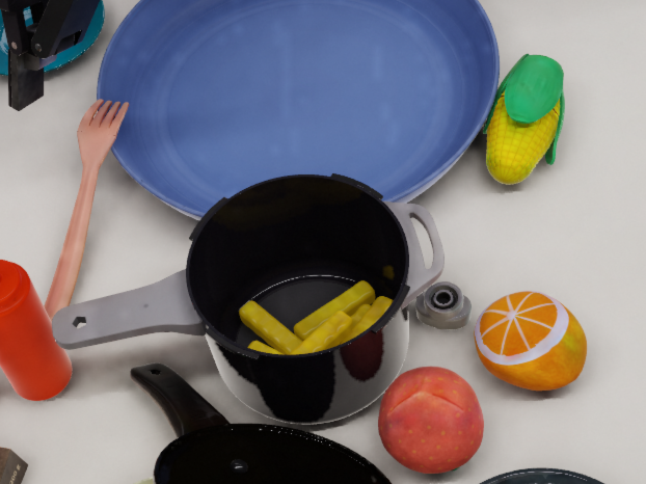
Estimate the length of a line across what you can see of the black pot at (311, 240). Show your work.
Actual size ~ 11.1 cm
Edges: (220, 374), (287, 175)
Apparent size = sqrt((287 - 220)**2 + (374 - 175)**2) = 210 px
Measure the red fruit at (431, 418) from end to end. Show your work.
Actual size ~ 5.4 cm
Edges: (431, 365), (431, 473)
Apparent size = 473 - 365 = 108 px
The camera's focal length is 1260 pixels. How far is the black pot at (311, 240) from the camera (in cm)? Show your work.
Distance from the camera = focal length * actual size / apparent size = 1260 * 11.1 / 210 = 66.6 cm
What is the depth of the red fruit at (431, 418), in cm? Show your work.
Distance from the camera = focal length * actual size / apparent size = 1260 * 5.4 / 108 = 63.0 cm
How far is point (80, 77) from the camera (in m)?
0.845
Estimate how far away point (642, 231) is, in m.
0.726
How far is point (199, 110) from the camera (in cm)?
80.2
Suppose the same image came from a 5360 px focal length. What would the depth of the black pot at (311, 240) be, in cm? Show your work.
Distance from the camera = focal length * actual size / apparent size = 5360 * 11.1 / 210 = 283.3 cm
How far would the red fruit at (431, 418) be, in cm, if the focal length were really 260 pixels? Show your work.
Distance from the camera = focal length * actual size / apparent size = 260 * 5.4 / 108 = 13.0 cm
